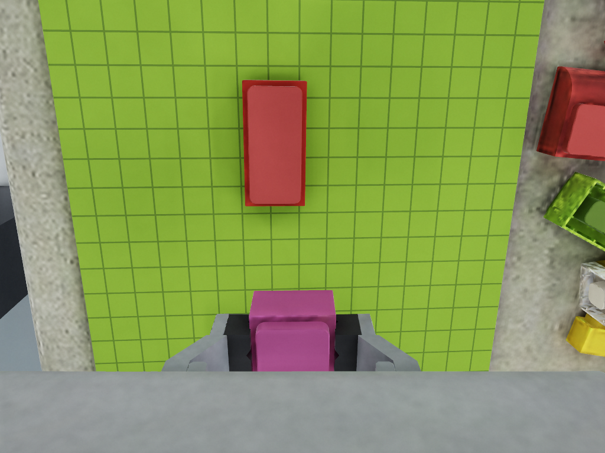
The alignment correction needed for the red toy brick at pixel [264, 184] in the gripper's frame is 1.6 cm left and 4.0 cm up.
The along-axis distance from the fingertips to the red toy brick at pixel [264, 184] works out to 6.9 cm.
